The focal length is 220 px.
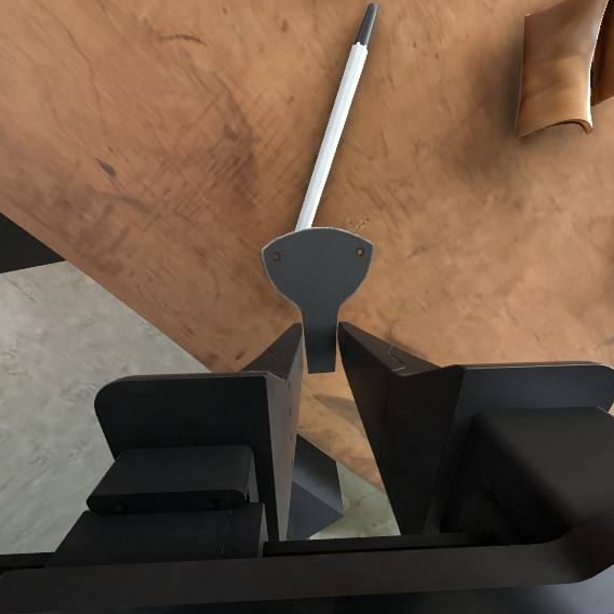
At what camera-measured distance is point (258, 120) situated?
115 mm

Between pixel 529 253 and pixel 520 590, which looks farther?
pixel 529 253

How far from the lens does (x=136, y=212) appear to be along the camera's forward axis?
13.0 cm

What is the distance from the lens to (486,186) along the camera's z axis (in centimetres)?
13.5

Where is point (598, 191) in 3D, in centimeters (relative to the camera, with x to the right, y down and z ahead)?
(18.1, -7.3, 14.0)

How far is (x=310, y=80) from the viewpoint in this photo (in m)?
0.11

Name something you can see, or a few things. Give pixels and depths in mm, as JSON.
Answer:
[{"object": "white marker pen", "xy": [328, 143], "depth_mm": 114}, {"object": "curled brown leather", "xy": [560, 41], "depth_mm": 94}]

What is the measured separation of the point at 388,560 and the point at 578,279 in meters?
0.23

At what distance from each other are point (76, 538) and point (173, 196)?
0.14 metres

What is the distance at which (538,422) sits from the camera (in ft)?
0.13

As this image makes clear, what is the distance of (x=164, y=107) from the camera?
11.0cm

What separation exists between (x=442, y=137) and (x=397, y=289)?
0.09 metres

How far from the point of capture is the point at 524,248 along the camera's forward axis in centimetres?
15.2

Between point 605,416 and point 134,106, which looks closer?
point 605,416

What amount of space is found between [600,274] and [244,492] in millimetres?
255

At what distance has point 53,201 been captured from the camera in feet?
0.41

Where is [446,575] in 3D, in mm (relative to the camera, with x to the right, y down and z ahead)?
(15, 28, 27)

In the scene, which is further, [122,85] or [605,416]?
[122,85]
